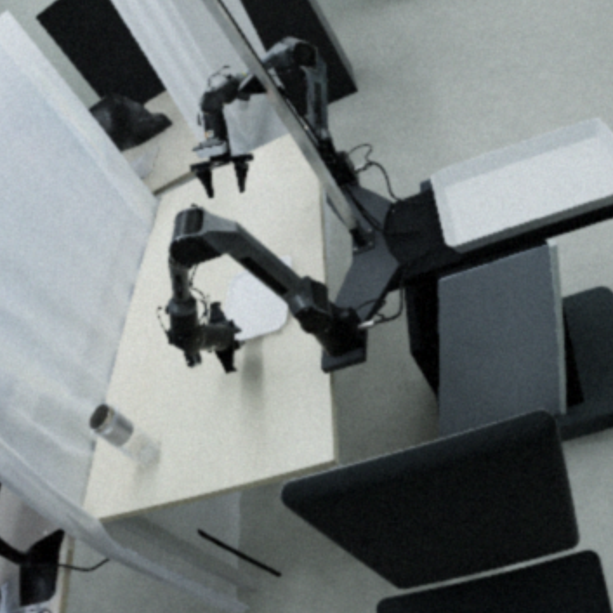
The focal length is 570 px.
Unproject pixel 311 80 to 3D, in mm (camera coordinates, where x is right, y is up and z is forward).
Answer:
(13, 579, 1392)

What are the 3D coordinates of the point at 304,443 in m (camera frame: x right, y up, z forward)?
(-0.004, -0.271, 1.110)

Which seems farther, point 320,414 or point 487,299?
point 487,299

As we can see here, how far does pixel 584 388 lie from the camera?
1.530 meters

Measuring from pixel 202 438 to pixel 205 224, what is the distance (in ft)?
1.753

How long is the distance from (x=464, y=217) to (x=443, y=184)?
15.2 centimetres

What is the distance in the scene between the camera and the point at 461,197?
1340 millimetres

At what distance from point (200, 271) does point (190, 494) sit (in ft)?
2.470

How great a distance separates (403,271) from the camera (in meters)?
1.244

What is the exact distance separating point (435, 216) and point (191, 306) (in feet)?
2.070

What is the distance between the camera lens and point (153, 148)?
272.2 cm

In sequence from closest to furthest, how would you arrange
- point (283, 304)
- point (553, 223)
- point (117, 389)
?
point (553, 223) < point (283, 304) < point (117, 389)

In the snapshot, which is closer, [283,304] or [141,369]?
[283,304]

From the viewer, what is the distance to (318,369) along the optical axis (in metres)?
1.224

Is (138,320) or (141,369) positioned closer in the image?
(141,369)

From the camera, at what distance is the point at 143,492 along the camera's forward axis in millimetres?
1232

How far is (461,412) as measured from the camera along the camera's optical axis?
153.1 cm

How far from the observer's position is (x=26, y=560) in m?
1.182

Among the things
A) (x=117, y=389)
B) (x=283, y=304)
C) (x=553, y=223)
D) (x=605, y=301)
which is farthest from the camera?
(x=605, y=301)

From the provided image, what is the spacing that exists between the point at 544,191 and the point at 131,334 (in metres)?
1.222

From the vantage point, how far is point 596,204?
3.547 feet

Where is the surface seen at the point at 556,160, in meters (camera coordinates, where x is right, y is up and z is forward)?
(0.597, 0.359, 1.260)

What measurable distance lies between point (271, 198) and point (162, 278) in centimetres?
43.3
